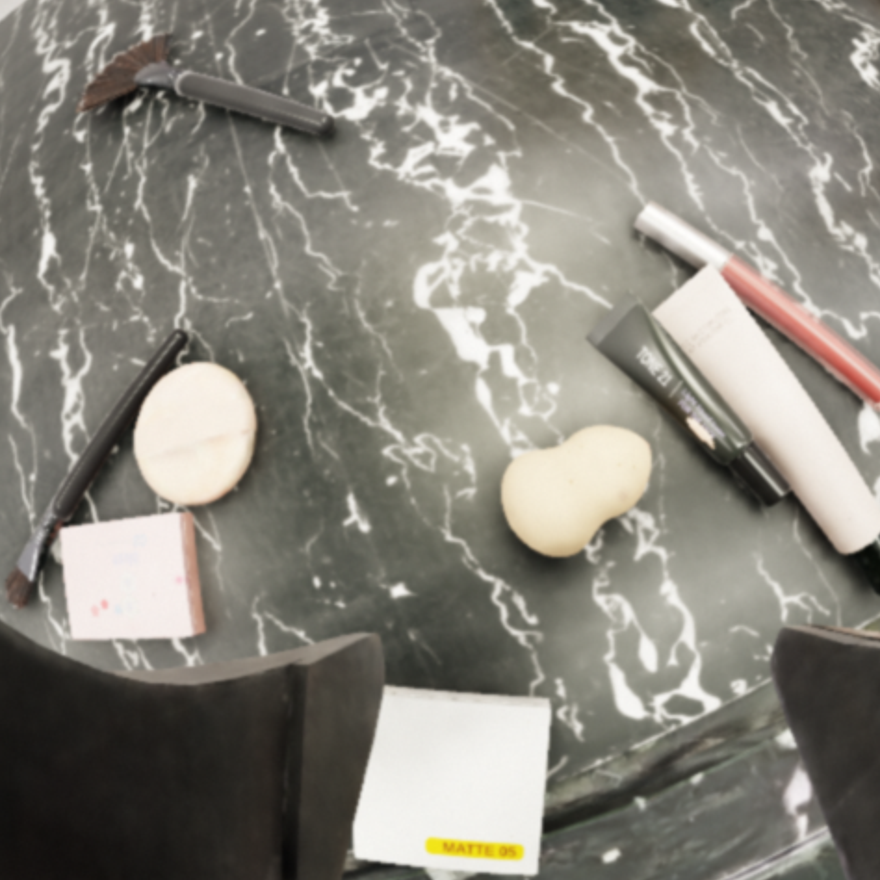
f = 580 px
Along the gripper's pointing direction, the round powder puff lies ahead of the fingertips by 0.107 m.
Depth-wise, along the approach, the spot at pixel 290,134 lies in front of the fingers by 0.211 m.
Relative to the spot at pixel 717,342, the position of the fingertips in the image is lower.
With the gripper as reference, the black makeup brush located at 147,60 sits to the left.
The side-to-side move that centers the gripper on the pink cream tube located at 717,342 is 0.059 m right.
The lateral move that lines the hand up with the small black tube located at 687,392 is 0.045 m right.
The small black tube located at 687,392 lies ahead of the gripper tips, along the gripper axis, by 0.114 m.
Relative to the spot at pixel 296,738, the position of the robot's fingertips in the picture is higher.
